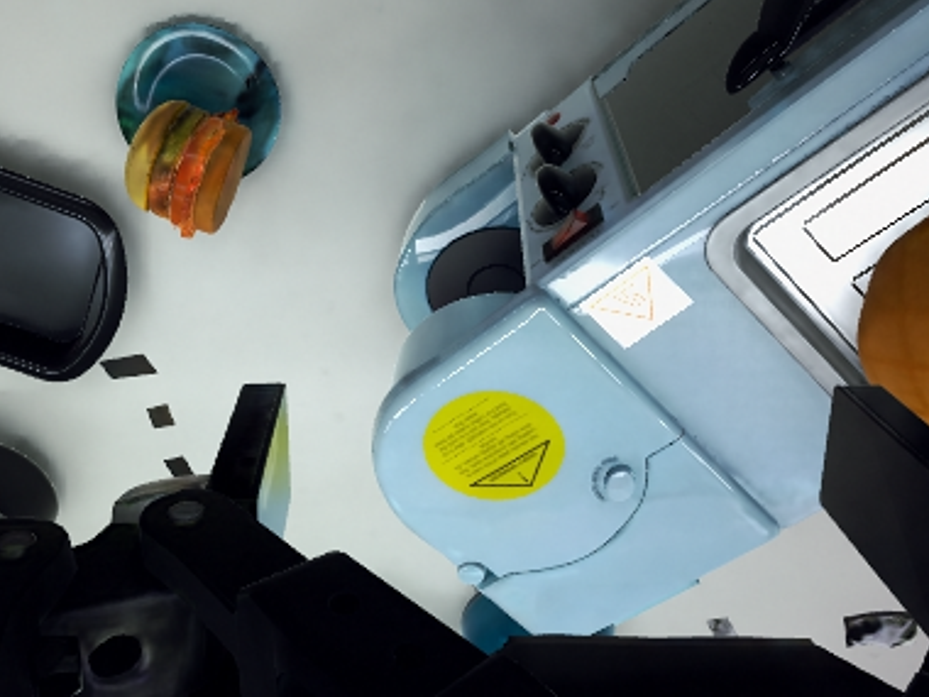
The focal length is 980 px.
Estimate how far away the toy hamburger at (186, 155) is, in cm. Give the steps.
Physical span ≈ 6.8 cm
Edge pixels: (166, 219), (202, 110)
Apparent span = √((202 - 166)² + (219 - 110)²) = 115 px
Distance from the camera = focal length × physical span / apparent span = 980 × 6.8 / 115 = 57.9 cm
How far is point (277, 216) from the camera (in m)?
0.642
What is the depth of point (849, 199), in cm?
38.9
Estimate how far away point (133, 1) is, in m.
0.582
